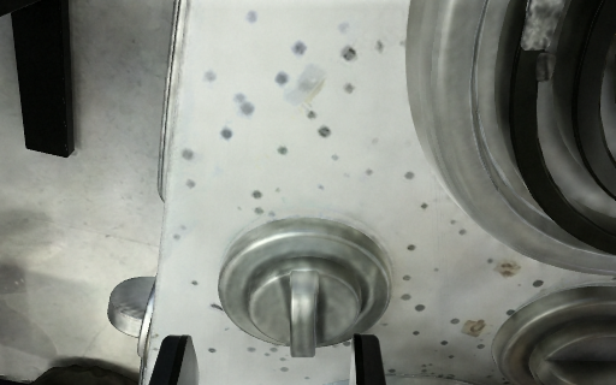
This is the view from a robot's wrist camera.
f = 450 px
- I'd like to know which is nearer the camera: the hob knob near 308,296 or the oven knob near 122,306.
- the hob knob
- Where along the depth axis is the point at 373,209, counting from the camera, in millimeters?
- 123 mm
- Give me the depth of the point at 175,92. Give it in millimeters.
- 241 mm
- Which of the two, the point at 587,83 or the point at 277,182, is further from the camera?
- the point at 277,182
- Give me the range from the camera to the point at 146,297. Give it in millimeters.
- 222 mm
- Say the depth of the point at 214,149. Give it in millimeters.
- 114 mm
